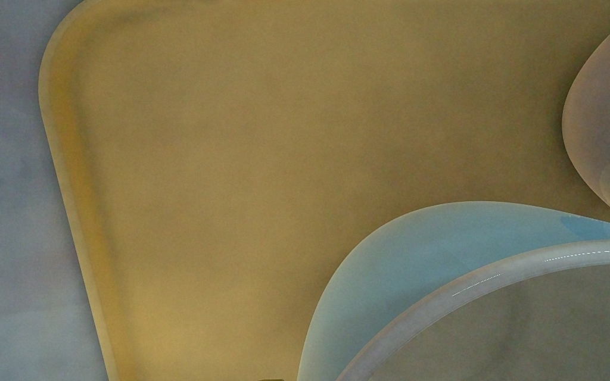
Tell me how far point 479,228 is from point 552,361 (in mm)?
89

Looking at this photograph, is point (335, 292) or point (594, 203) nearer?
point (335, 292)

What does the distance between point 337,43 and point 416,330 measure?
141mm

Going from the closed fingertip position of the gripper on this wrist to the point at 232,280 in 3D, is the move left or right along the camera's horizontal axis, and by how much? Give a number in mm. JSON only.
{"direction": "left", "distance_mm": 26}

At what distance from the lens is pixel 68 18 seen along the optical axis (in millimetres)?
175

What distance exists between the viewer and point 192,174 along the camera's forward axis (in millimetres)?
191

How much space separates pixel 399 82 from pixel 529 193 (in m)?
0.06

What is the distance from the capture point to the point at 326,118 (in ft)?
0.62

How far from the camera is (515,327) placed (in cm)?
16.3

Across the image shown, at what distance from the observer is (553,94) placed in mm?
187

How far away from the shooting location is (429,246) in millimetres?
84

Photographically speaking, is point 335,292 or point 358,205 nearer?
point 335,292

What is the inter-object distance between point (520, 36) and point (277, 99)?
8.6 centimetres

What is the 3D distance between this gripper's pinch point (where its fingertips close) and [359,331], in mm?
28

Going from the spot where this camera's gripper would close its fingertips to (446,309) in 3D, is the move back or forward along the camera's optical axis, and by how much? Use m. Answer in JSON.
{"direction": "back", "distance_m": 0.030}

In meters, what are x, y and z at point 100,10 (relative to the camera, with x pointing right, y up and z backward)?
(-0.067, 0.059, -0.179)

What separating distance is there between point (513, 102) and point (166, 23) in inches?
4.81

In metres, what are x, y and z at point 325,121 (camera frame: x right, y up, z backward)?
(0.007, 0.024, -0.189)

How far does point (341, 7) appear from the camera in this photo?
0.609 ft

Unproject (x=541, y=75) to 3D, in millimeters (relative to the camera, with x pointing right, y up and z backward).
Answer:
(81, 39, -187)

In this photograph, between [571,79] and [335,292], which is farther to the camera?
[571,79]

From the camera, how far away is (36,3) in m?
0.19

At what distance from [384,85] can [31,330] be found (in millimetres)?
157

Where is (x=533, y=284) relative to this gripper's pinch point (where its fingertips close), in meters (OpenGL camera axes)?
(0.065, 0.009, -0.063)

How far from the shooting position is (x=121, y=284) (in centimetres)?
19.4
